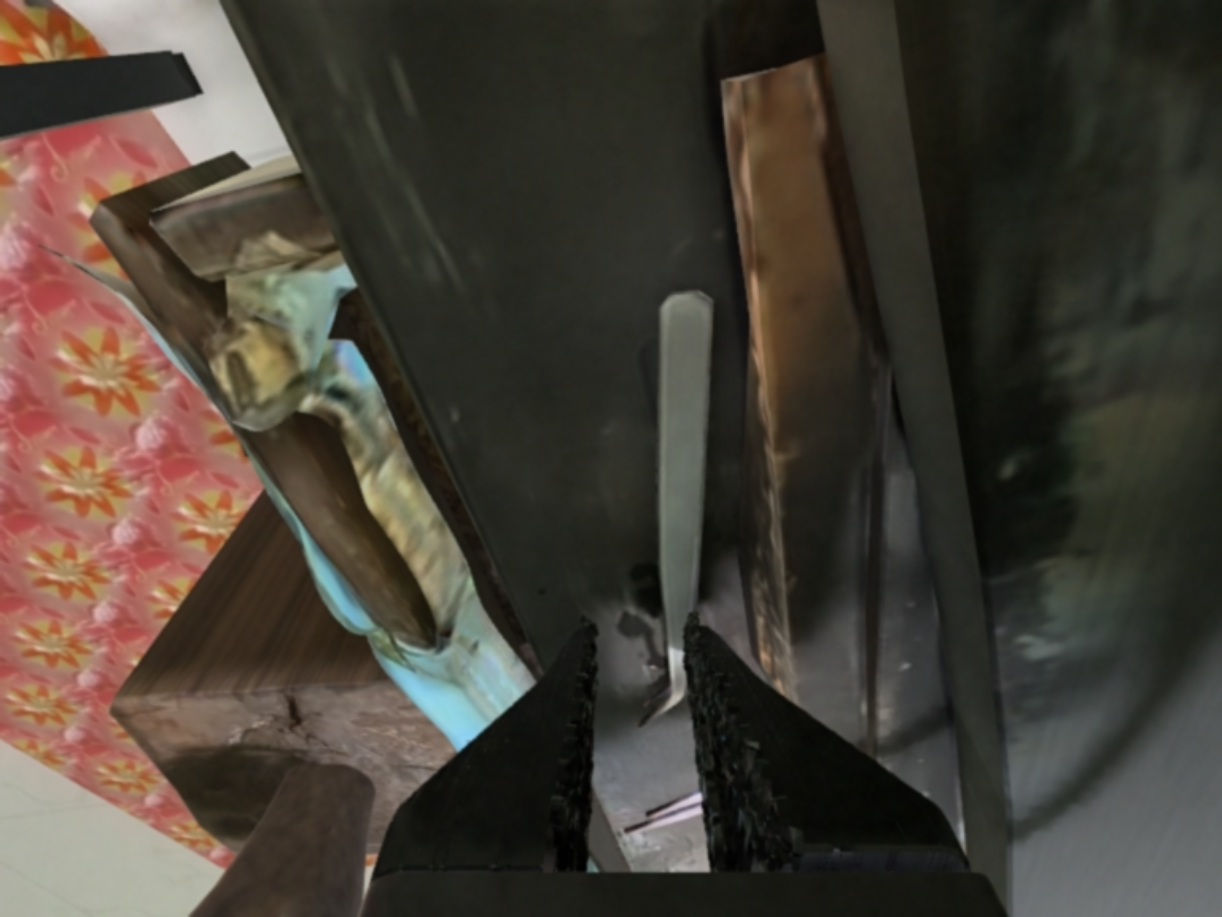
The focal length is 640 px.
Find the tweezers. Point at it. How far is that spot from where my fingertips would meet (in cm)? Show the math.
Where the fingertips would meet: pixel (641, 642), depth ≈ 15.4 cm
Tweezers: pixel (678, 470), depth ≈ 13.4 cm
Forward = object depth − fingertip depth = 13.4 − 15.4 = -2.0 cm
Right of the fingertips ≈ 0.7 cm
Down from the fingertips ≈ -4.2 cm
Total distance = √(forward² + right² + down²) = √((-2.0)² + 0.7² + (-4.2)²) = 4.7 cm
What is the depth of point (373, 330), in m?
0.206
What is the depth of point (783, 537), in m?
0.124
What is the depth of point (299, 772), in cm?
30.3
